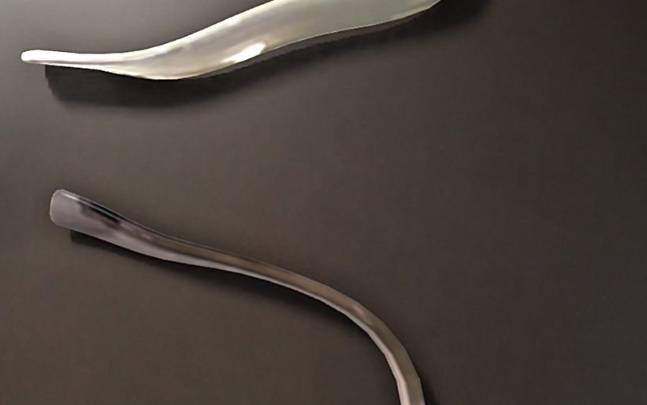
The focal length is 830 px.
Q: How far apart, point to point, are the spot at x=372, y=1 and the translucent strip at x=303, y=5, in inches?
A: 0.5 in.
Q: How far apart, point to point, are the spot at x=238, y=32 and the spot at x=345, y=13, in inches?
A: 0.8 in.
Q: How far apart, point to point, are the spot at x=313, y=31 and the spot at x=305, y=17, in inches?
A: 0.2 in.
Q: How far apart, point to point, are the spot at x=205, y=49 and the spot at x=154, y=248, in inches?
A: 1.5 in.
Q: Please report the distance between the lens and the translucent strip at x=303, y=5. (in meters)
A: 0.151 m.
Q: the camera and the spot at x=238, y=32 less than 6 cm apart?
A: No.
